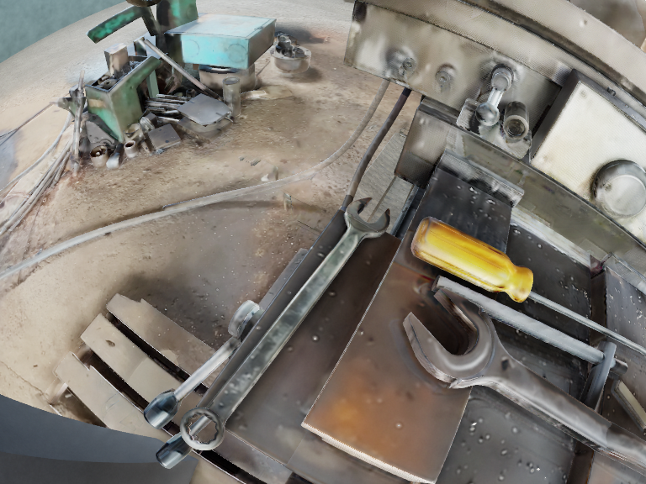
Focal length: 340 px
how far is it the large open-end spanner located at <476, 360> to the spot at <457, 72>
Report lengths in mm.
Approx. 251 mm.

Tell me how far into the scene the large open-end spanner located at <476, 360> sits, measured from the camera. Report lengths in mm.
Approx. 196 mm.

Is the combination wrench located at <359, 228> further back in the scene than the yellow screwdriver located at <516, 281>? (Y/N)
Y.

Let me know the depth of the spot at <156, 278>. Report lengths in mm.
Approx. 1122 mm.

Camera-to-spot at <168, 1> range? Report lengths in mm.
Approx. 1502 mm.

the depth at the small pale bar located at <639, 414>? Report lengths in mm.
Approx. 177 mm.

